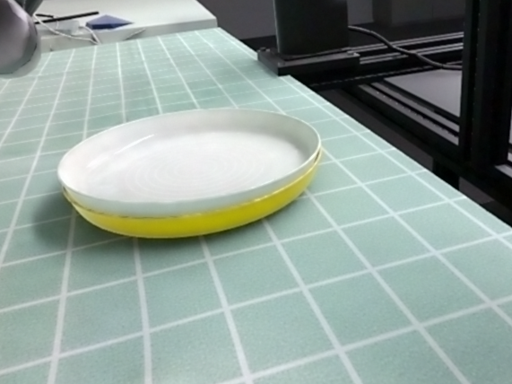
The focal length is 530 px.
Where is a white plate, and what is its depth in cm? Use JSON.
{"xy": [159, 152], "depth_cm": 42.1}
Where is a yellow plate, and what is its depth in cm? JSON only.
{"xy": [139, 223], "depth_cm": 30.3}
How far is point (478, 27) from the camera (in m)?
0.411
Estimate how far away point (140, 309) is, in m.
0.260
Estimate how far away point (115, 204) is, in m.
0.300
